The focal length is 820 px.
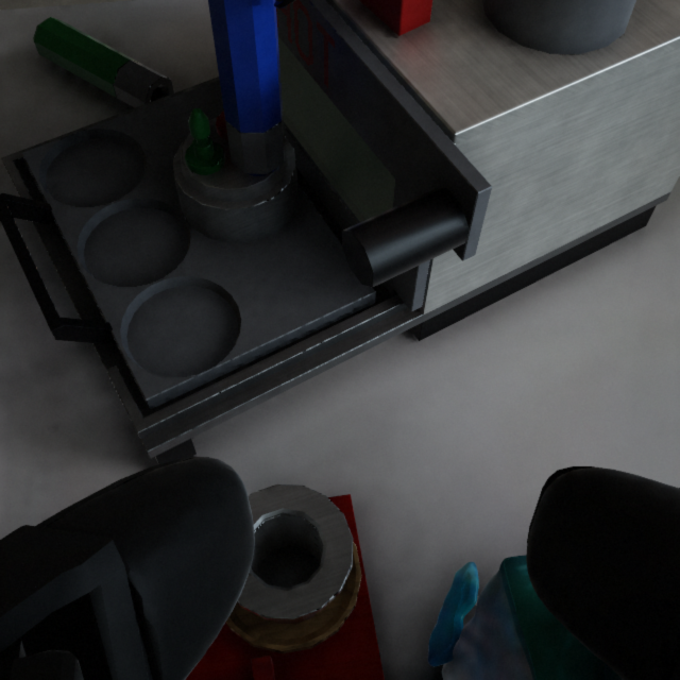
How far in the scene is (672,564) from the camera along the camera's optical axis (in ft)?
0.298

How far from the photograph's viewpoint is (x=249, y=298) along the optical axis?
30.2cm

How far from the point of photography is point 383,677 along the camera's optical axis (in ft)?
0.848

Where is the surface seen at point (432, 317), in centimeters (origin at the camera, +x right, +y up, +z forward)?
(3.6, 0.9, 31.4)

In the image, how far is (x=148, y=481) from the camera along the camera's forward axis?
0.105m

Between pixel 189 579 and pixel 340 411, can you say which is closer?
pixel 189 579

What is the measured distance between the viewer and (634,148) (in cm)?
29.4

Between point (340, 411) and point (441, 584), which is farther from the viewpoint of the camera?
point (340, 411)

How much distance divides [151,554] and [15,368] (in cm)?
25.4

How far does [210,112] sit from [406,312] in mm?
127

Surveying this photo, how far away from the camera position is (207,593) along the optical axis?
3.91 inches

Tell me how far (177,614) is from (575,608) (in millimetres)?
48

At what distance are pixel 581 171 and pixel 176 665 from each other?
23.8 centimetres

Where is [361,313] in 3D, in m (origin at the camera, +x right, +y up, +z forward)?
(0.008, 0.010, 0.302)

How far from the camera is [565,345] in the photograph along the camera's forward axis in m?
0.330

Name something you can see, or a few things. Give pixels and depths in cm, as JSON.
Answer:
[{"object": "rack", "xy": [180, 260], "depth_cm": 31.5}, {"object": "green handle", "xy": [138, 78], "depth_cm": 38.1}]

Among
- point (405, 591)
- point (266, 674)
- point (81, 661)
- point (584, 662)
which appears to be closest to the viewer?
point (81, 661)

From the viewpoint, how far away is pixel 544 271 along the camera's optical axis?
0.342 m
